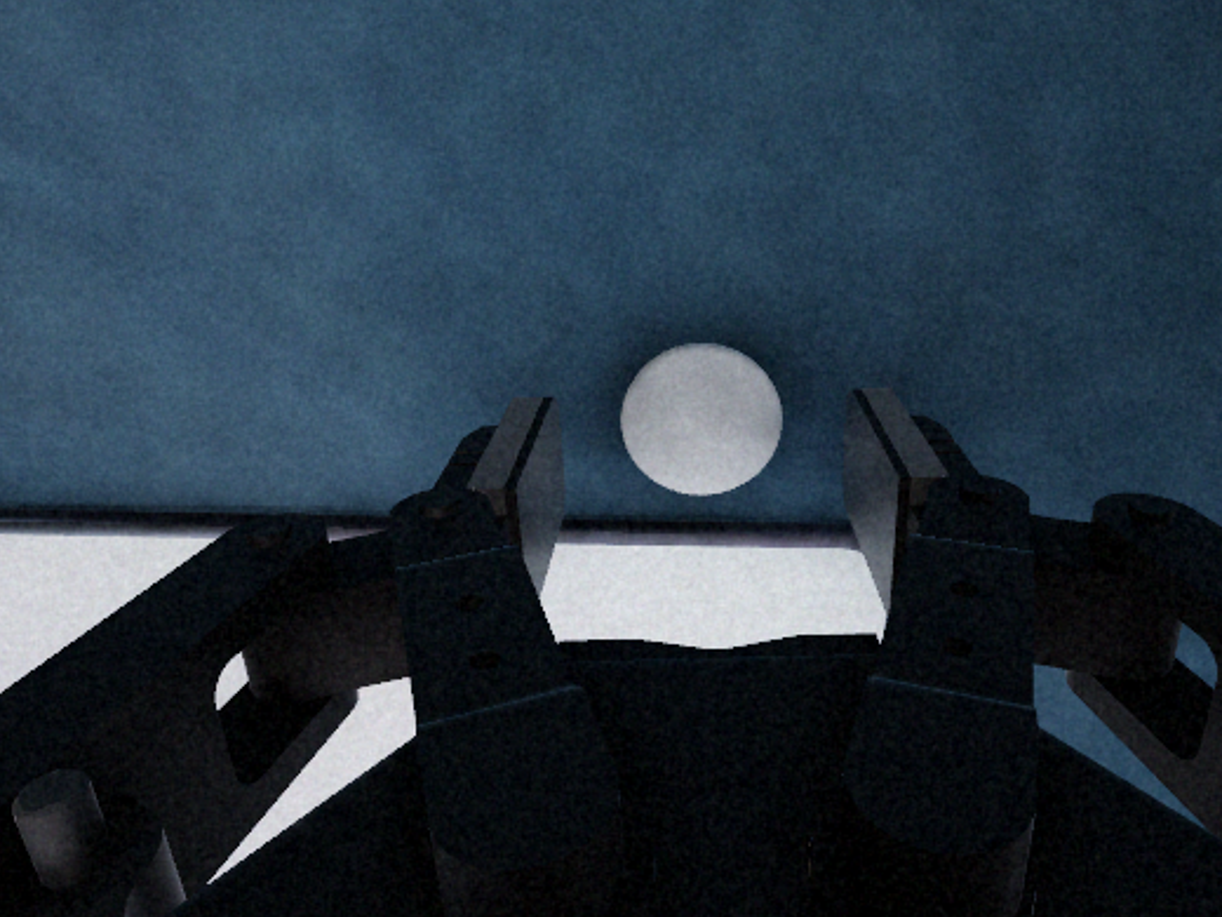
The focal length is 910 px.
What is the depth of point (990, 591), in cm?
8.2
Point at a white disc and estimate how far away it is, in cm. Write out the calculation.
Pixel: (708, 407)
Opposite edges: (646, 474), (756, 364)
Apparent size = √((756 − 646)² + (474 − 364)²) = 156 px
Physical size ≈ 2.9 cm
Distance from the camera = focal length × physical size / apparent size = 910 × 2.9 / 156 = 16.9 cm
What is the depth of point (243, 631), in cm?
9.2
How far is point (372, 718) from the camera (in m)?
0.19
